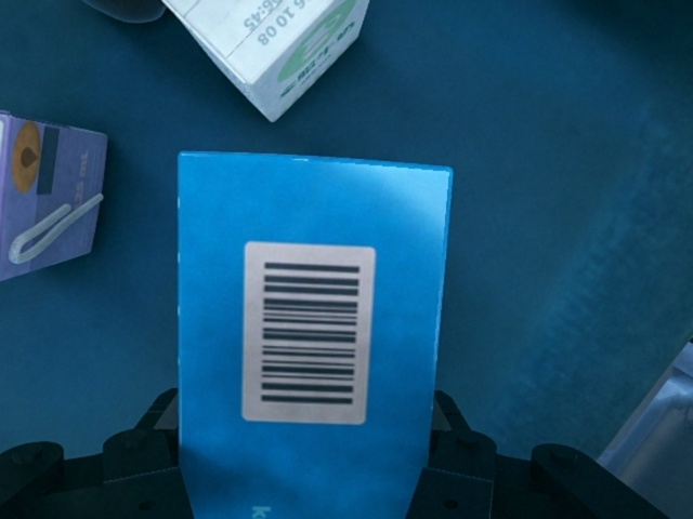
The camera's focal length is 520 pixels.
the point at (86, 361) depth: 288 millimeters
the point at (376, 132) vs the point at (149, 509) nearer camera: the point at (149, 509)
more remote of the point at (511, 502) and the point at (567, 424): the point at (567, 424)
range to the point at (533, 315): 300 millimeters
